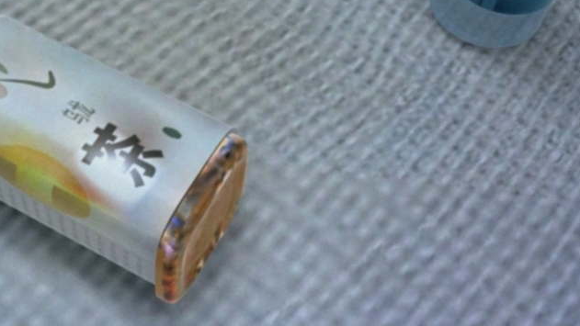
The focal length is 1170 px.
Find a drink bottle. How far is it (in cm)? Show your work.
Position in the image: (55, 127)
Opposite edges: (5, 203), (92, 57)
Span in the image = √((92 - 5)² + (203 - 57)²) = 170 px
Physical span ≈ 6.8 cm
Depth = focal length · physical span / span in the image = 1170 · 6.8 / 170 = 46.8 cm
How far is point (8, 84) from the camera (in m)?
0.449
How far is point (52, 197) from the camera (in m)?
0.438
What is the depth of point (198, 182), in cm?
42.5
